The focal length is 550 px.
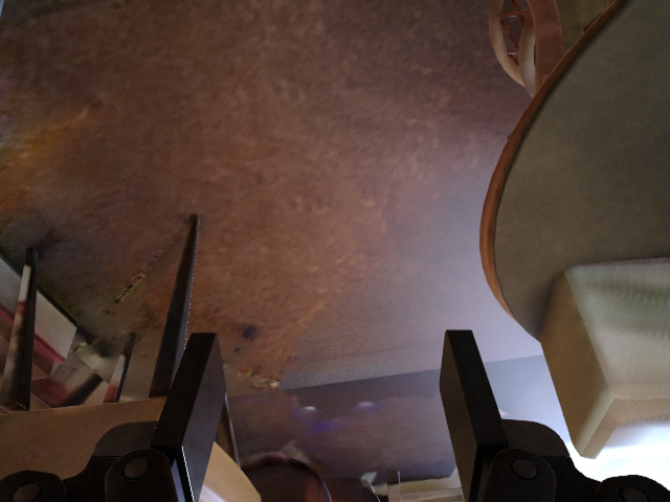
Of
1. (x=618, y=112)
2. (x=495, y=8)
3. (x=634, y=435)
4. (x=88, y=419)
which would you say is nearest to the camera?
(x=618, y=112)

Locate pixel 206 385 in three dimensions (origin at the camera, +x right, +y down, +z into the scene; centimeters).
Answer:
(-3.1, 3.2, 13.1)

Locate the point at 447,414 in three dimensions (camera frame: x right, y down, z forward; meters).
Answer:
(0.029, 0.042, 0.142)

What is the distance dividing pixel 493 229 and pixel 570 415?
6.27 inches

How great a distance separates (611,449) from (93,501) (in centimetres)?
39.8

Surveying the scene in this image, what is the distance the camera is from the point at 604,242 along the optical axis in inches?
16.08

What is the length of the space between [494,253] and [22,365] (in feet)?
2.797

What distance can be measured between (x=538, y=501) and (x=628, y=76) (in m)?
0.293

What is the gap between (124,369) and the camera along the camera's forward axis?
1348 mm

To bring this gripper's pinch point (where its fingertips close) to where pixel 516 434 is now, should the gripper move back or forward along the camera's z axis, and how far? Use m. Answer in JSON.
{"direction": "back", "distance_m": 0.037}

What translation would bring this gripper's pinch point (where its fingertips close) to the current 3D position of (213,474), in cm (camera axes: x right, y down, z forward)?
(-20.7, 35.3, 78.2)

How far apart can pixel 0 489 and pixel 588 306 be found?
385 mm

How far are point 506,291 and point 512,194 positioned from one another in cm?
9.9

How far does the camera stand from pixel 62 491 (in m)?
0.100

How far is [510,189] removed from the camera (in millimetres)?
367

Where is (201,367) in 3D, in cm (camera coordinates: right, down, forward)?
(-3.2, 2.8, 13.0)

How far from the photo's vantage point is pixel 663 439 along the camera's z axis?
388mm

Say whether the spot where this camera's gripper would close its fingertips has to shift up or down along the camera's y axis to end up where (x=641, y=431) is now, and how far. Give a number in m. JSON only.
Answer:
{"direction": "down", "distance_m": 0.097}

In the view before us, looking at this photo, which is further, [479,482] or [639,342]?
[639,342]

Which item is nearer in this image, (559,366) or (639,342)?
(639,342)

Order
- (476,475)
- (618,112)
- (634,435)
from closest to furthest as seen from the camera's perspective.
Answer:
1. (476,475)
2. (618,112)
3. (634,435)

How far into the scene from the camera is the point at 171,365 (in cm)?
88.9

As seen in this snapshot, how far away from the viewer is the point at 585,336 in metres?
0.388

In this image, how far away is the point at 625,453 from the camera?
40.5 cm

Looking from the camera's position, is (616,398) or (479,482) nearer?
(479,482)

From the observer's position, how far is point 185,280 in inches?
39.70

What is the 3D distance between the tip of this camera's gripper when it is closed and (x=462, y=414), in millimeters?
42
